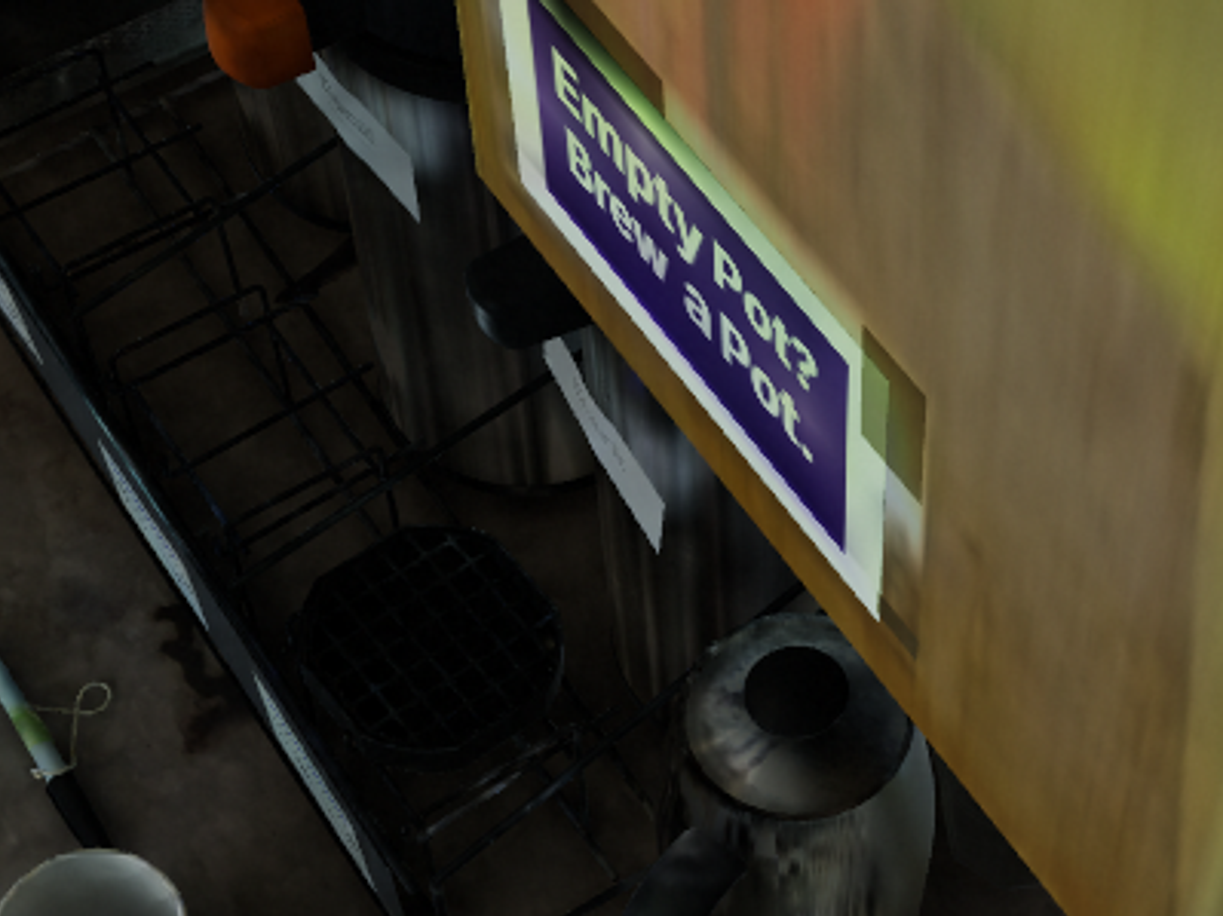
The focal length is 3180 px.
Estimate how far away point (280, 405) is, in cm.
155.6
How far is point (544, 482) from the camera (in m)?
1.50
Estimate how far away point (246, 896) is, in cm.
141.9
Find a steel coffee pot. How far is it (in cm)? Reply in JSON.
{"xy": [783, 893], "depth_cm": 123.9}
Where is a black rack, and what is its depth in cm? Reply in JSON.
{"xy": [108, 442], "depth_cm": 144.2}
